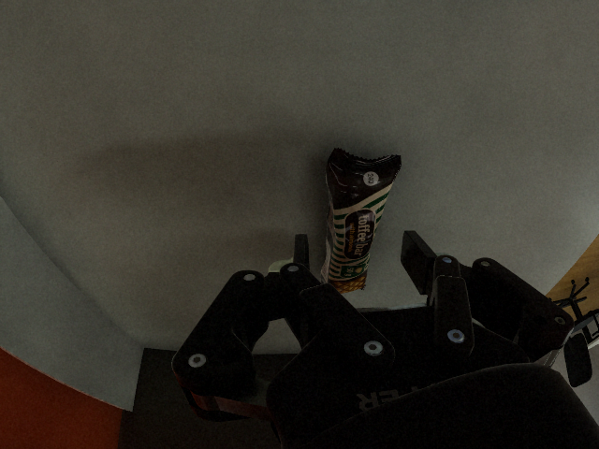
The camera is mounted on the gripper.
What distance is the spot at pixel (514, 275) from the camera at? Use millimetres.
102 millimeters
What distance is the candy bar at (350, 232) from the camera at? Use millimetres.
155 millimeters
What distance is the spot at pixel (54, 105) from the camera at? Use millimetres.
113 millimeters
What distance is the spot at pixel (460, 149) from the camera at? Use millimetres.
147 millimeters
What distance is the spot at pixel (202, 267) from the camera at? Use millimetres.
220 millimeters
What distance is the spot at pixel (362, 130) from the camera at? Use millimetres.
140 millimeters
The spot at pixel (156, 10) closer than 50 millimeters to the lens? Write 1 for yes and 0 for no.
0
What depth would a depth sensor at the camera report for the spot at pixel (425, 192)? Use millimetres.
170 millimeters
